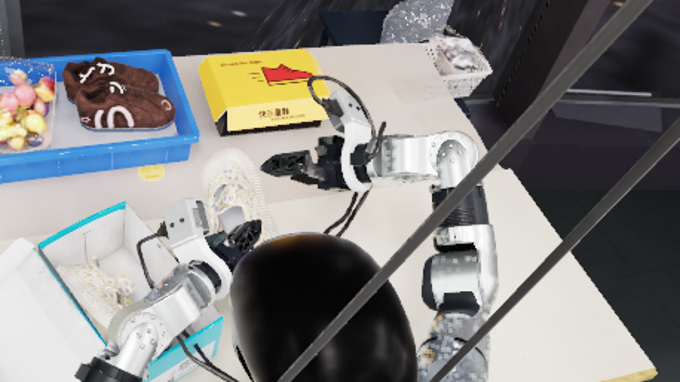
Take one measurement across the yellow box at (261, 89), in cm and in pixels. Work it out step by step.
True span: about 15.6 cm
Opposite edges: (258, 52), (266, 132)
Span in the image = sqrt((266 - 258)^2 + (132 - 52)^2) = 80 px
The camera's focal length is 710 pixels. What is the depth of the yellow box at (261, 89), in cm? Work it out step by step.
Depth = focal length * true span / span in the image = 710 * 15.6 / 80 = 138.4 cm
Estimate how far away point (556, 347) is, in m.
1.045
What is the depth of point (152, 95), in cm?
121.8
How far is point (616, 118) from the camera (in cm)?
242.8
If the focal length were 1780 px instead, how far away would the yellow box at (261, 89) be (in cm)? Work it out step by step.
Depth = focal length * true span / span in the image = 1780 * 15.6 / 80 = 347.1 cm
